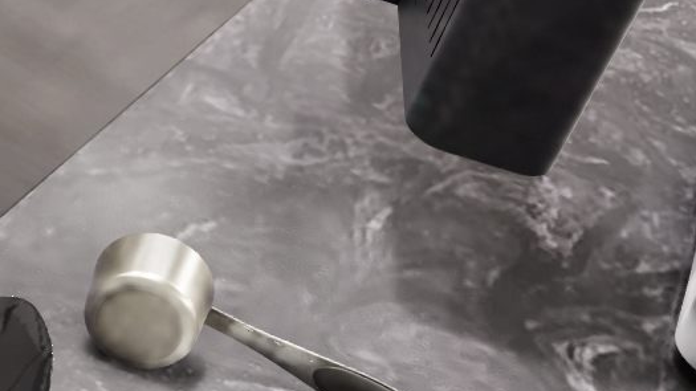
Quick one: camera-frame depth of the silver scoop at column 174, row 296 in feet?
4.1

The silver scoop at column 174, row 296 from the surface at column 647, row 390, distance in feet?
0.7

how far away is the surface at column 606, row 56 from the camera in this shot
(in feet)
4.2

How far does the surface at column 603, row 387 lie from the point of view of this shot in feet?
4.5

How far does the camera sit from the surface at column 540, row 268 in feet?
4.6

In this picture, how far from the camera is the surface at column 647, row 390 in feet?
4.5

